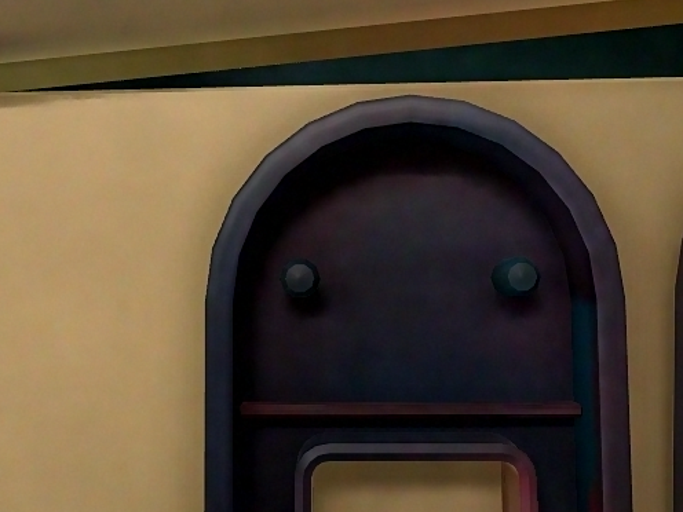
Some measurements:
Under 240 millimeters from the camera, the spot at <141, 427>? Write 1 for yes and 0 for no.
1
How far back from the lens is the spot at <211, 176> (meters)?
0.101 meters
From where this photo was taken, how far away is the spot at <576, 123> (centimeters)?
10.3 centimeters
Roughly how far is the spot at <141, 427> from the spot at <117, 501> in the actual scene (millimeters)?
10 millimeters
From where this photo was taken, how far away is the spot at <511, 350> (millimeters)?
99 millimeters
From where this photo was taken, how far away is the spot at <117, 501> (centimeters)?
9.9 centimeters
